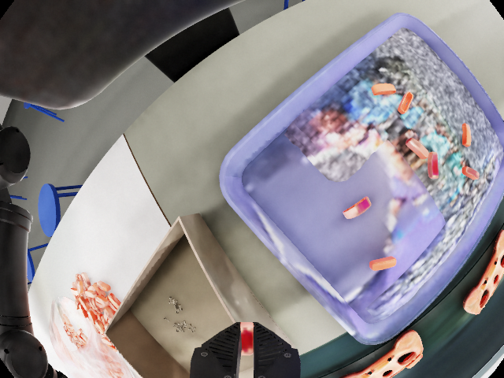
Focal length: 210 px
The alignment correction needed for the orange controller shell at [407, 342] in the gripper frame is 21.7 cm to the right and 8.4 cm down.
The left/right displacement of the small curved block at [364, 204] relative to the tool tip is 12.5 cm to the right.
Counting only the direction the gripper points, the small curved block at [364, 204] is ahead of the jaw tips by 4.3 cm.
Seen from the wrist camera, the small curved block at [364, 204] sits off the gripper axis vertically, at 11.3 cm up.
